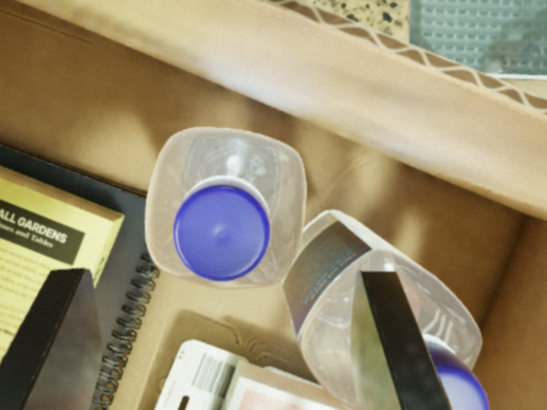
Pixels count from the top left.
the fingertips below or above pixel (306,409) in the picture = above
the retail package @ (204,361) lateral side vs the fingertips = left
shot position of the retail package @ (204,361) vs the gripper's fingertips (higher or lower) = lower
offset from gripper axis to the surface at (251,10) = right 0.4 cm, up 5.2 cm
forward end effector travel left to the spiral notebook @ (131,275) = 18.7 cm
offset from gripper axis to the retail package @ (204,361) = left 2.2 cm, down 17.7 cm
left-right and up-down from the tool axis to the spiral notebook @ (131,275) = left 6.7 cm, down 13.5 cm
